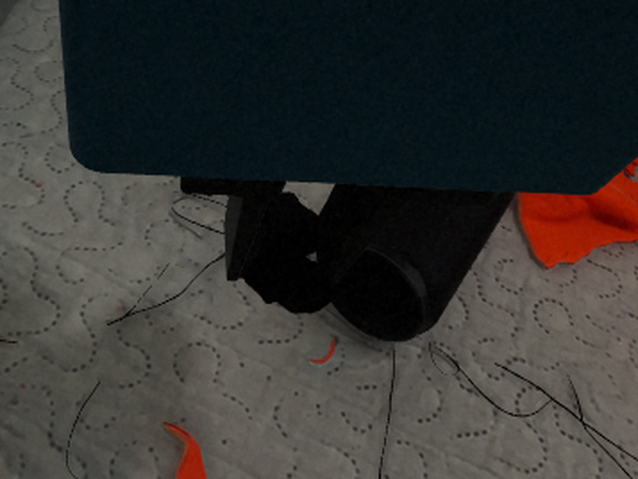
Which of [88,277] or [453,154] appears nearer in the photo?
[453,154]

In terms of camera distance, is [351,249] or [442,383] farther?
[442,383]

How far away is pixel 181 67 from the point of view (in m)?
0.121

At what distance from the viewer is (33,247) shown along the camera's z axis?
0.301 metres

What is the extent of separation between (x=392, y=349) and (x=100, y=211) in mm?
155

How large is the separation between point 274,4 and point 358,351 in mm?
219

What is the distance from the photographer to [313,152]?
152 mm

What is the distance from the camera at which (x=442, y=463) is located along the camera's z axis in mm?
289

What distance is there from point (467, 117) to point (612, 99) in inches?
1.21

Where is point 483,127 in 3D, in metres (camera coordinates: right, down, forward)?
(0.036, -0.025, 0.152)

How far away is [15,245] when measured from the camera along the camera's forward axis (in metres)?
0.300

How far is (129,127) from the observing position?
136mm

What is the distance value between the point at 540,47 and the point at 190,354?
0.207 meters

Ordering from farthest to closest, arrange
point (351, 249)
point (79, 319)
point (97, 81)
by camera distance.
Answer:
point (79, 319) → point (351, 249) → point (97, 81)

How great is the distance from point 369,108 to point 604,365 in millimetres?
247

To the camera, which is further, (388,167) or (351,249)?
(351,249)

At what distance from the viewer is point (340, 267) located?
0.237 m

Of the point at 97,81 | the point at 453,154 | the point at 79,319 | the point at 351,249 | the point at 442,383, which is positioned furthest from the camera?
the point at 442,383

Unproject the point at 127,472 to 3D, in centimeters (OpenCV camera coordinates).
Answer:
(-7.3, 8.8, 25.6)

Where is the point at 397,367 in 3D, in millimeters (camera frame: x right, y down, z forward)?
(34, 56, 309)

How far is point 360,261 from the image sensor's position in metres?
0.321

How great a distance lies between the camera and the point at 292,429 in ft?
0.923

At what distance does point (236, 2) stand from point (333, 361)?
0.216 meters
